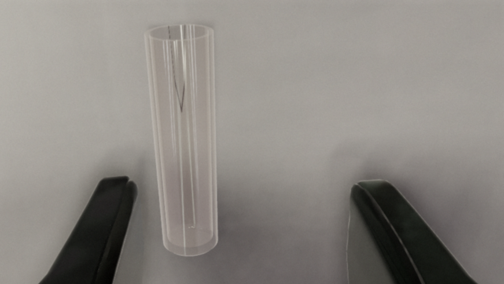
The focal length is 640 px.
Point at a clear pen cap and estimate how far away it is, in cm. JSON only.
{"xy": [181, 87], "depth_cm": 9.0}
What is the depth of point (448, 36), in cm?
10.0
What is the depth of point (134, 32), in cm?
9.5
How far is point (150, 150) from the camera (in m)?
0.104
